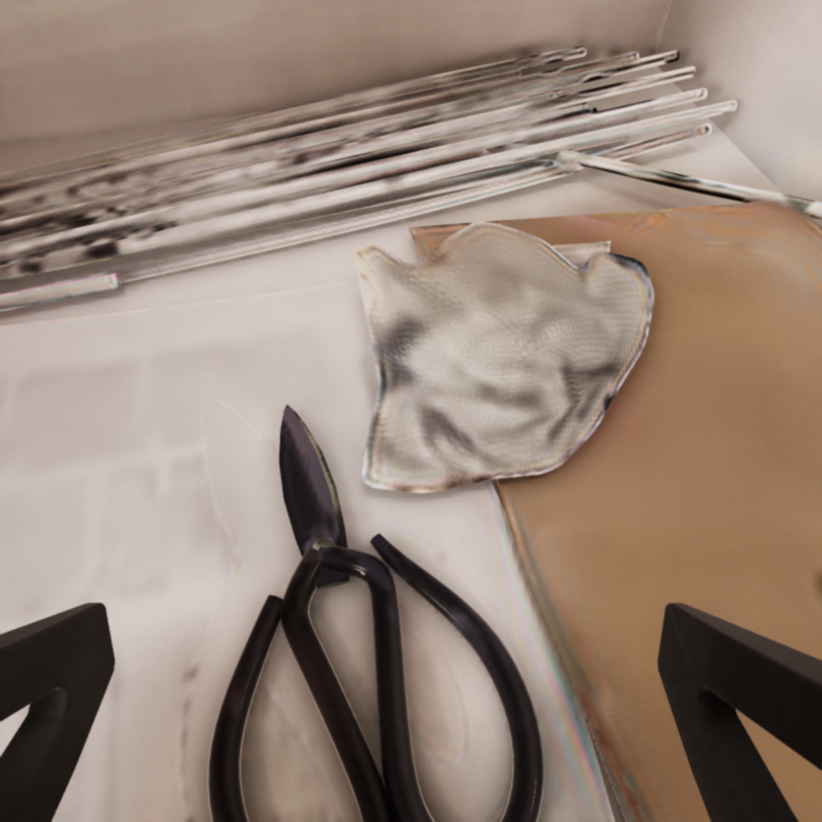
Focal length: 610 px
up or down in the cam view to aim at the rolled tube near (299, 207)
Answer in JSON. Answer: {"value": "up"}
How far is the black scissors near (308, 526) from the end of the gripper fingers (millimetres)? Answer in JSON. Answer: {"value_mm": 98}
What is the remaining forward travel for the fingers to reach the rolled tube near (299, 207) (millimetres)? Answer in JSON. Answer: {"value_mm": 221}
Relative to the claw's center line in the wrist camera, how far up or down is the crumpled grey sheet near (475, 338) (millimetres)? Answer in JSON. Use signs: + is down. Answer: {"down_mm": -34}
